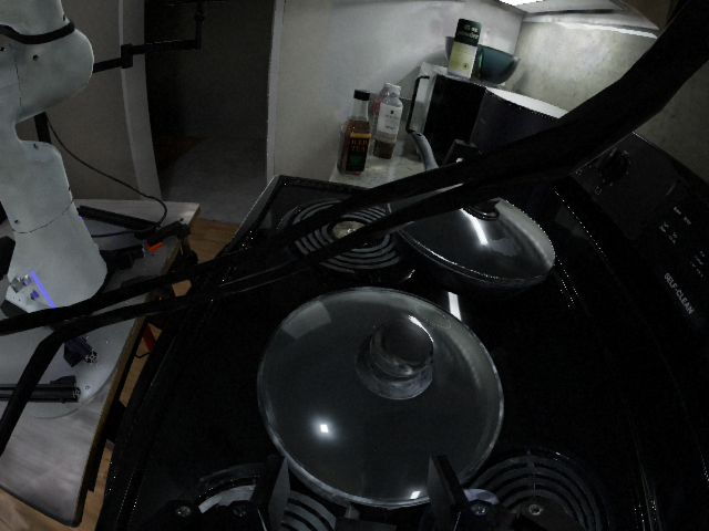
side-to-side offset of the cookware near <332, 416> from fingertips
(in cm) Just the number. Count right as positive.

-1.6

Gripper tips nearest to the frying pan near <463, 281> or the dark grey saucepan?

dark grey saucepan

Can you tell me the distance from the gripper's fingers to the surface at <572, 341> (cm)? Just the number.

41.6

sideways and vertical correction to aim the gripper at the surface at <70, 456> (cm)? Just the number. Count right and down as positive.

-35.6, 14.4

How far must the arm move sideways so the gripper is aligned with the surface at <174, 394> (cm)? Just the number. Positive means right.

-17.9

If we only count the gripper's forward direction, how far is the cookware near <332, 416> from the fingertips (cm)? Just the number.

6.2

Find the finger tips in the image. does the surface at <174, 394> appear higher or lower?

higher

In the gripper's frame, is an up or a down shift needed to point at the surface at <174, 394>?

down

